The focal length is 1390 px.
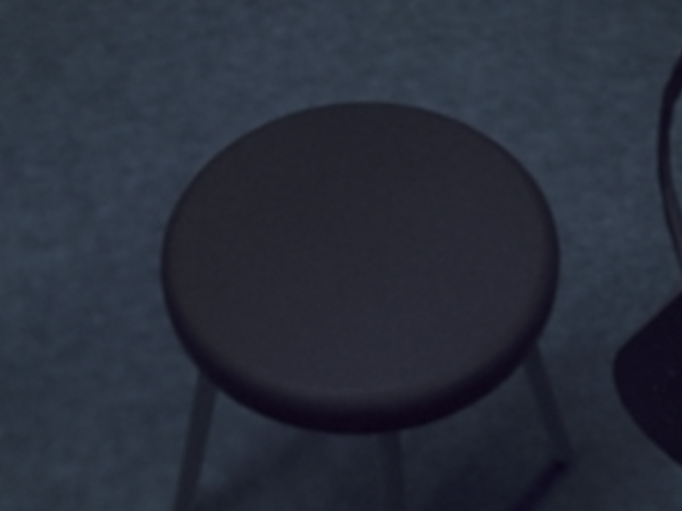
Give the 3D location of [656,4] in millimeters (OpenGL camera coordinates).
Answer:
(449, 358, -1973)

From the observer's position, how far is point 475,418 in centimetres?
156.1

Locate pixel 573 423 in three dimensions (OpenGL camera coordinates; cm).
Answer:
(25.8, -18.6, -155.1)

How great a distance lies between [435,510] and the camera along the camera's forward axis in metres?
1.492

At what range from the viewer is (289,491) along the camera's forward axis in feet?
4.972

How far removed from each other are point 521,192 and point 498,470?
42.9cm

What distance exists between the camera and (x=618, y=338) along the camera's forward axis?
1619 millimetres

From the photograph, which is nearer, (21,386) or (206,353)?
(206,353)

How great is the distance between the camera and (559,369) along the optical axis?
1596 millimetres

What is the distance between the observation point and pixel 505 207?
1.190 meters

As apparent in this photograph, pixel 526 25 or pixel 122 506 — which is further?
pixel 526 25

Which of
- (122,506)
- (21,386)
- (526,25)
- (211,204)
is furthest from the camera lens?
(526,25)

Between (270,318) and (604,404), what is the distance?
57.2 centimetres

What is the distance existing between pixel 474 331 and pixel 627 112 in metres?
0.821

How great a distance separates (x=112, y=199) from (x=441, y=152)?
682mm

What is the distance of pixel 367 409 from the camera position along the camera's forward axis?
1082 millimetres

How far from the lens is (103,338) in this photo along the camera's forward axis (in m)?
1.657
